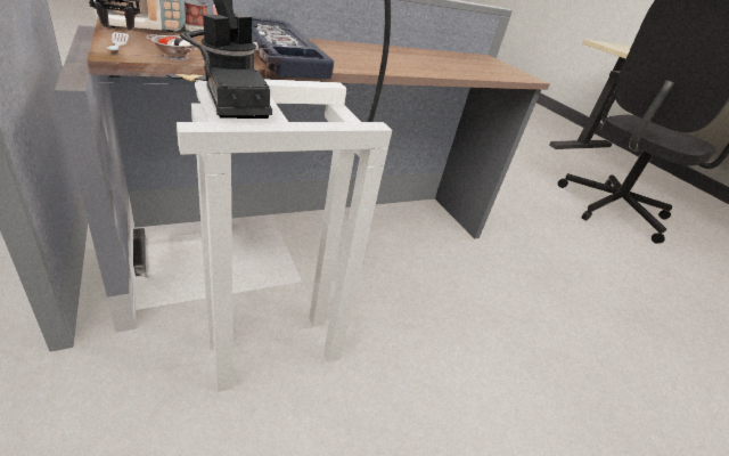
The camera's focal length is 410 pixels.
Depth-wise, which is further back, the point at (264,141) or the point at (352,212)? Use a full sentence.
Comparing how far the point at (264,141) and the point at (352,212) are from the camera, the farther is the point at (352,212).
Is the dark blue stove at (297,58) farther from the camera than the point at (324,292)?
No.
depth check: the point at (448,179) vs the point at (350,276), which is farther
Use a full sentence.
Comparing how far the point at (448,179) and the point at (350,276) are from the camera, the farther is the point at (448,179).
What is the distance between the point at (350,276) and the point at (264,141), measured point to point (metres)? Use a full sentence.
The segment joining the point at (350,276) and the point at (264,141) has a length of 0.432 m.
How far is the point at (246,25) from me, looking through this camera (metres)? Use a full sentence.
In camera coordinates, the point at (246,25) has a depth of 0.786 m.
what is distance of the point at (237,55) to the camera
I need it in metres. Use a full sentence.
The z-distance from the camera to the point at (237,55) is 0.764 m.
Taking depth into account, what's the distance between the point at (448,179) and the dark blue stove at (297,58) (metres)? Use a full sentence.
The dark blue stove at (297,58) lies at a distance from the point at (448,179) of about 1.186 m.
